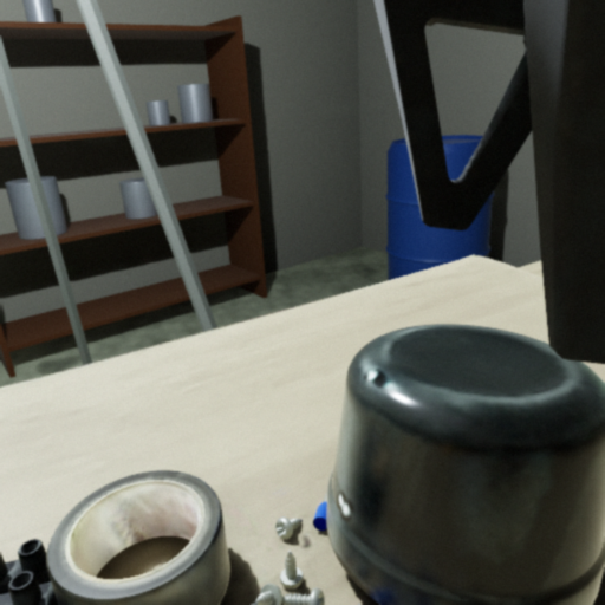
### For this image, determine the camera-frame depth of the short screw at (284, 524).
~15.4 centimetres

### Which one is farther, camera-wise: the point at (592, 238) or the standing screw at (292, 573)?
the standing screw at (292, 573)

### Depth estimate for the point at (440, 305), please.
~30.8 centimetres

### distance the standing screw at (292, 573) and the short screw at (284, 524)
~1.6 centimetres

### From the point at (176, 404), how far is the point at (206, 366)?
~3.2 centimetres

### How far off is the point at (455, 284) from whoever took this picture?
~33.5 centimetres

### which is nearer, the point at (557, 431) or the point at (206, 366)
the point at (557, 431)

